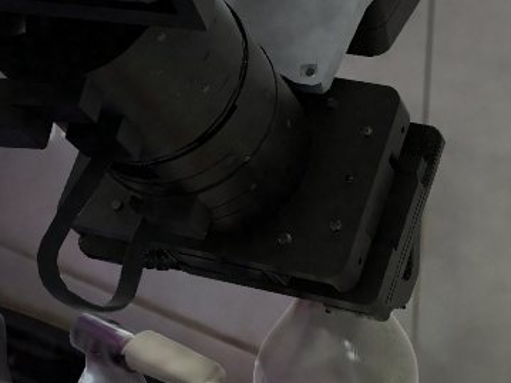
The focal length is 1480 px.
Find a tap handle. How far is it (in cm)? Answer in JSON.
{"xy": [94, 335], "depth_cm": 67.8}
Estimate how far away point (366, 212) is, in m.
0.449
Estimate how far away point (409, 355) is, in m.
0.577
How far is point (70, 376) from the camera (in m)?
0.772
